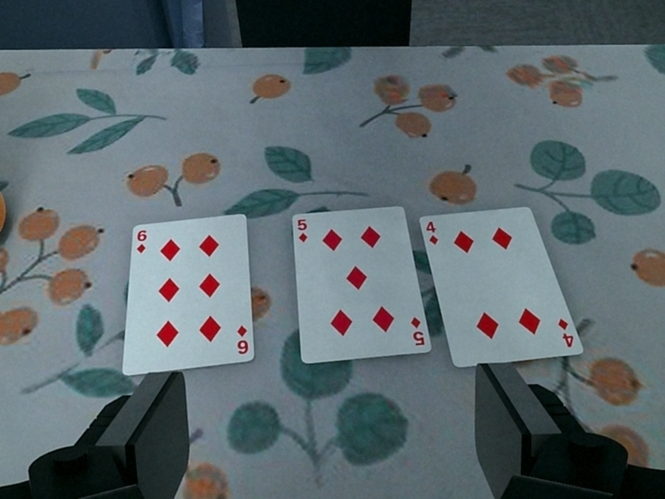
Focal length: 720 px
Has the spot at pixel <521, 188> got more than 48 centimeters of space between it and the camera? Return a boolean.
false
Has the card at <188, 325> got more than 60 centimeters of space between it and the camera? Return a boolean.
false
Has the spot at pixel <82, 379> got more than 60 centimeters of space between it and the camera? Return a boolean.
false
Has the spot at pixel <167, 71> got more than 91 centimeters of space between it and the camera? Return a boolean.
false
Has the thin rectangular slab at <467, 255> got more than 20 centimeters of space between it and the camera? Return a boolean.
true
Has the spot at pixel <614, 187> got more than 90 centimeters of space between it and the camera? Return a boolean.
false
